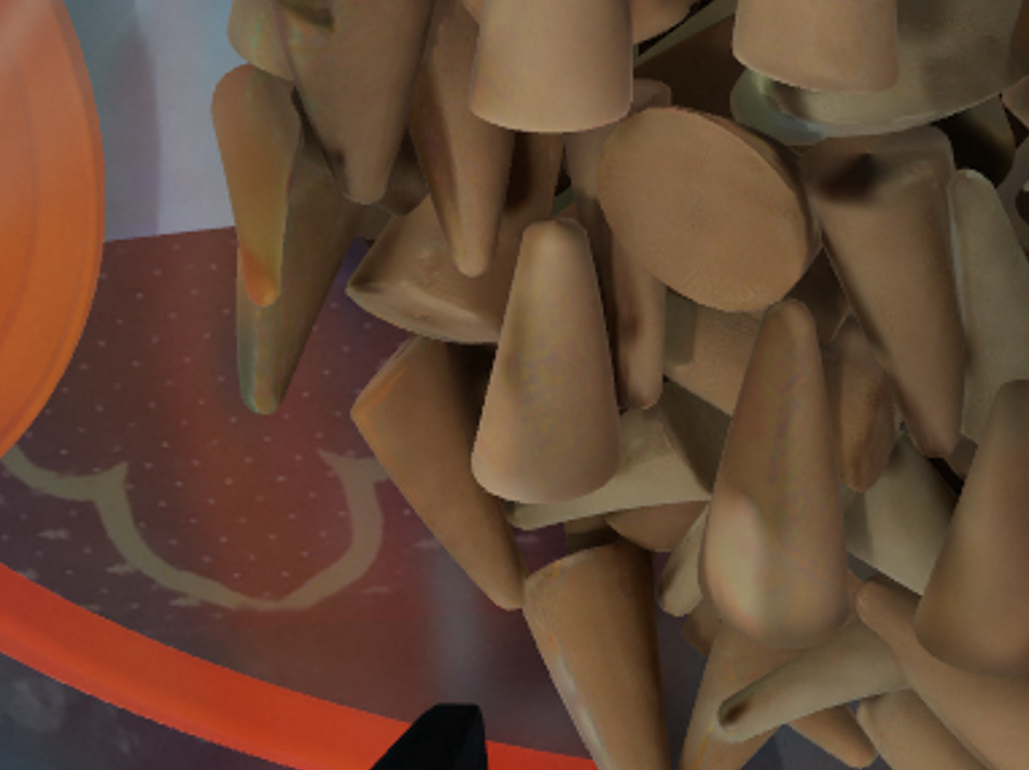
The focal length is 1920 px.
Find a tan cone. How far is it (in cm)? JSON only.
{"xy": [806, 596], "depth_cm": 23.0}
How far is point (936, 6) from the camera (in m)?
0.212
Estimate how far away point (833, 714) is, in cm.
26.6
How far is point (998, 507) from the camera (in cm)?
23.1
